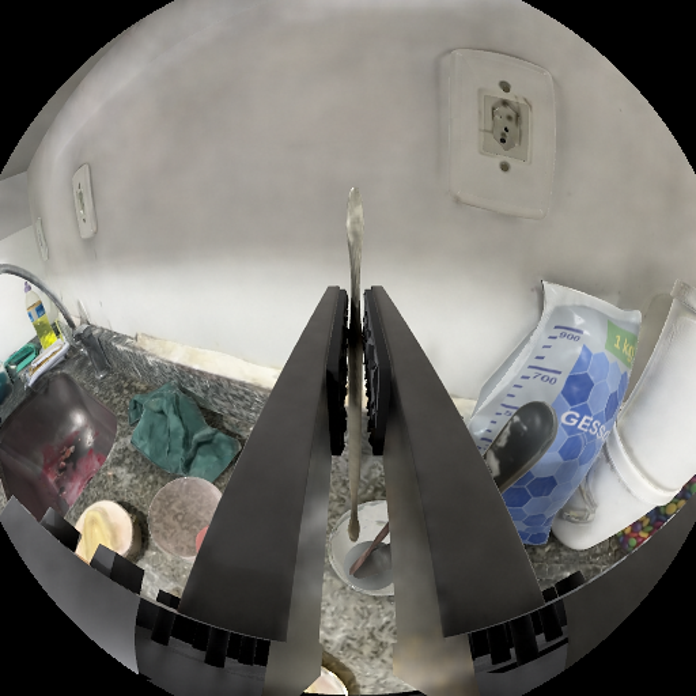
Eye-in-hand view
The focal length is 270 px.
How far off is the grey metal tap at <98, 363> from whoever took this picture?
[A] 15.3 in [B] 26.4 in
A
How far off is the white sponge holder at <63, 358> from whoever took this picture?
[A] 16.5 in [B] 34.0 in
A
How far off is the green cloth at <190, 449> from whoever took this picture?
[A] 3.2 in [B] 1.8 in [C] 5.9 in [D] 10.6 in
D
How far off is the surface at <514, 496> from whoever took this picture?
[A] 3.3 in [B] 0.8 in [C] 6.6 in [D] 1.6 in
C
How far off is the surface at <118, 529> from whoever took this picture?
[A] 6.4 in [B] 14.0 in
A
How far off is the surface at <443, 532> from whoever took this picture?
0.7 in.
